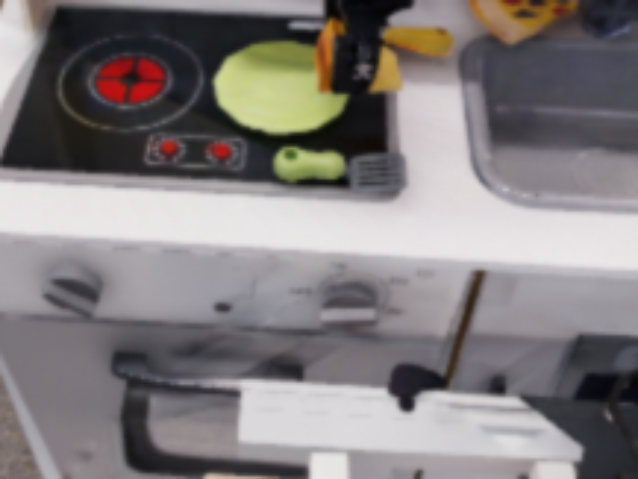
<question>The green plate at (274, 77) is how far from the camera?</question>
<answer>64.7 centimeters</answer>
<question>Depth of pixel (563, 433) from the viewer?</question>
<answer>51.0 centimeters</answer>
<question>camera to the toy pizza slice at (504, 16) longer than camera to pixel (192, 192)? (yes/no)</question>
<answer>Yes</answer>
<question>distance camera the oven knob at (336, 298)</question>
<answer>57.7 centimeters</answer>
